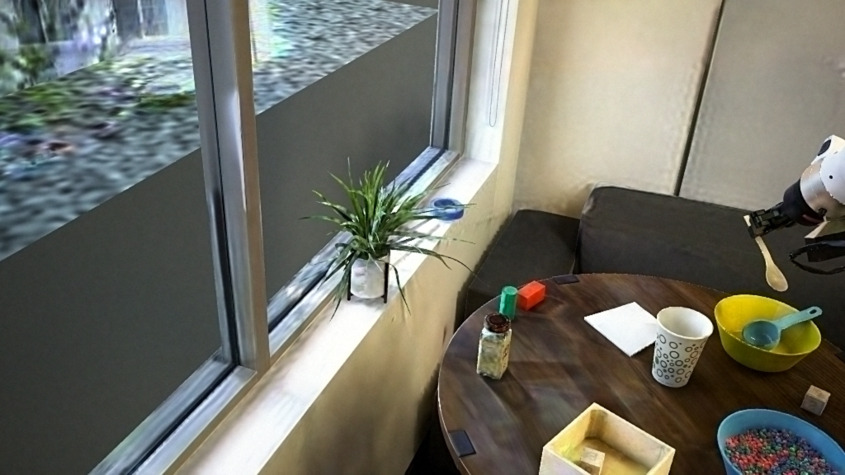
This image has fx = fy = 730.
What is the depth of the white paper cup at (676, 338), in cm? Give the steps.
Actual size ≈ 13.3 cm
Opposite edges: (656, 379), (692, 309)
Size in the image = √((692 - 656)² + (379 - 309)²) = 79 px
Distance = focal length × actual size / size in the image = 730 × 13.3 / 79 = 122.9 cm
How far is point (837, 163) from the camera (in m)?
1.037
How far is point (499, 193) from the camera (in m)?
2.629
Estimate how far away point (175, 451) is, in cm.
129.2
